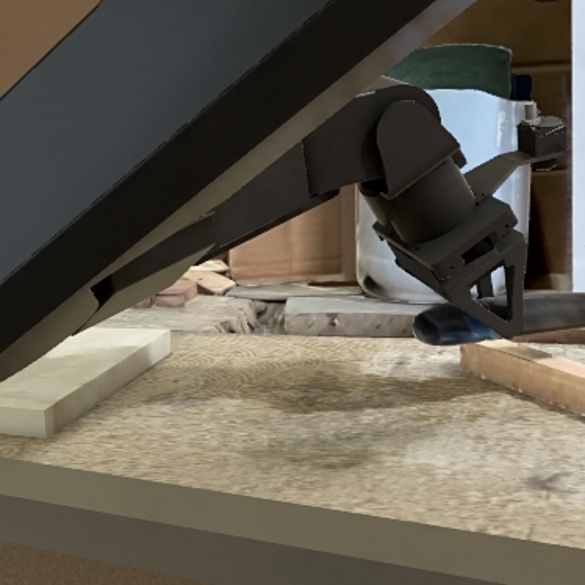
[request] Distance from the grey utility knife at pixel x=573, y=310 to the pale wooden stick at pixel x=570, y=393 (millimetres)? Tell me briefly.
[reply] Estimated: 60 millimeters.
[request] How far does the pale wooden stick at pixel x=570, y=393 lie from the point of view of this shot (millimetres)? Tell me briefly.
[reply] Roughly 818 millimeters.
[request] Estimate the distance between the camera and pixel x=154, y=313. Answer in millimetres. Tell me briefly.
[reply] Maybe 1191 millimeters.
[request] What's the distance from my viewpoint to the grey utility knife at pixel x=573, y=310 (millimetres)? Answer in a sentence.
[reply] Its depth is about 833 millimeters.
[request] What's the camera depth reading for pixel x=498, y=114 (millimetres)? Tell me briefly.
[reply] Looks like 1148 millimeters.
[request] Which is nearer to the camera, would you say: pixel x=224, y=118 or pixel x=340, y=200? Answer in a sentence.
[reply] The nearer one is pixel x=224, y=118.
